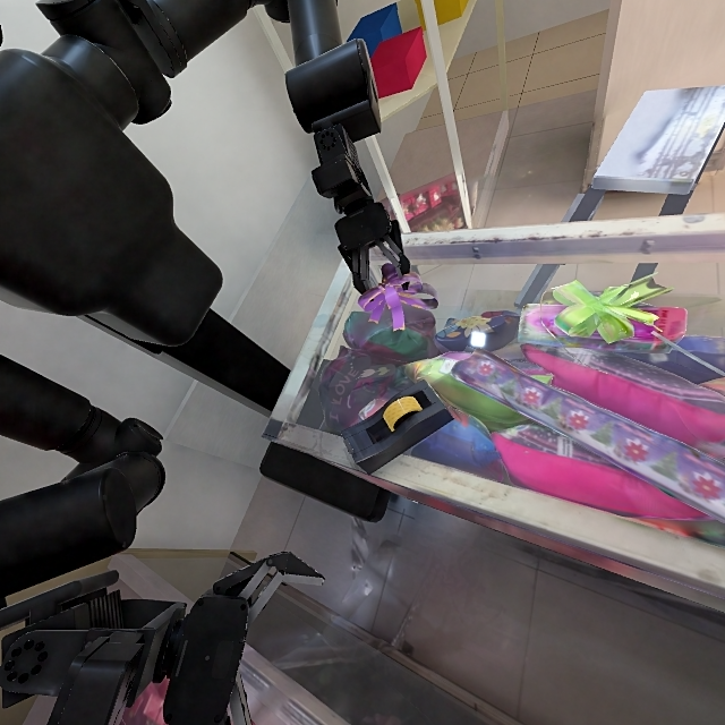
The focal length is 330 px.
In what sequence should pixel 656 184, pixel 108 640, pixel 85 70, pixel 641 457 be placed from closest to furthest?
pixel 108 640, pixel 641 457, pixel 85 70, pixel 656 184

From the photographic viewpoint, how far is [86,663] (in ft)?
0.592

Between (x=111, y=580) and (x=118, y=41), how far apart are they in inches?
25.43

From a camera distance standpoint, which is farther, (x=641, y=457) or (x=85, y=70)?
(x=85, y=70)

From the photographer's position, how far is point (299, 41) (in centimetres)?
47.6

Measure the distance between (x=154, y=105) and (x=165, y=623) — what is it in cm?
65.9

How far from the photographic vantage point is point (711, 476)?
320mm

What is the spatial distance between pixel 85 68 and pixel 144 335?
0.355 metres

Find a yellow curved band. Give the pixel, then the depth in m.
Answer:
(404, 404), 0.426 m

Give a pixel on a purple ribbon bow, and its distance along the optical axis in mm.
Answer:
(395, 299), 501 mm

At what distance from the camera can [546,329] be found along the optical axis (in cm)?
44.3

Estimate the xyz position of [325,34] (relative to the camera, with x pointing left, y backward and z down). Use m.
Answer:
(0.051, -0.467, -0.457)

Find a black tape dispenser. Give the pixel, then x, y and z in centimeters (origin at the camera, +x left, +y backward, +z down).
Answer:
(382,444), at (-2.6, -43.9, 10.8)

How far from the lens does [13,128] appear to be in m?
0.355

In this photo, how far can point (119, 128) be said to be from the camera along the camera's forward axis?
45.2 centimetres

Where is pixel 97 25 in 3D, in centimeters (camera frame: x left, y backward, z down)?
(33.4, -42.3, -42.5)

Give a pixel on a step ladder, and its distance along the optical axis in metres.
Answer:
[673, 137], 0.670 metres

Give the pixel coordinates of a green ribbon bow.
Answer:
(613,305)

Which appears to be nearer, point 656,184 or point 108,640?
point 108,640

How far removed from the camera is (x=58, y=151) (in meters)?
0.388

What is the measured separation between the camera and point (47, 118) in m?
0.376

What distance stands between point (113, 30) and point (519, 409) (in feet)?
2.347

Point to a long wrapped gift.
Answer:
(560, 412)
